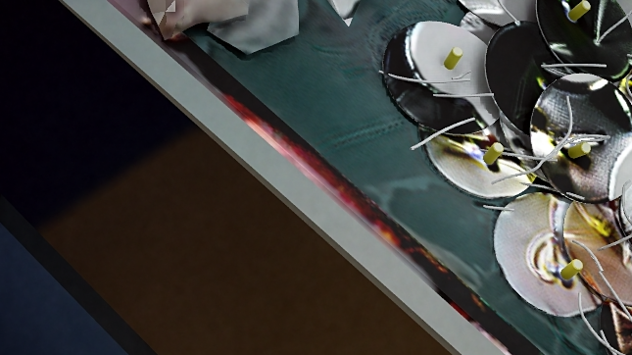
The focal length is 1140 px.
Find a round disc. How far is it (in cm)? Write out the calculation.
Position in the image: (522, 242)
Edges: (521, 196), (565, 317)
Size in the image = √((565 - 521)² + (317 - 196)²) = 129 px
Physical size ≈ 7.6 cm
Distance from the camera = focal length · physical size / size in the image = 1140 · 7.6 / 129 = 67.2 cm
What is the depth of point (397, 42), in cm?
67.4
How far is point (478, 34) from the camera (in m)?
0.70
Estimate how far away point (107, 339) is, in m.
1.02
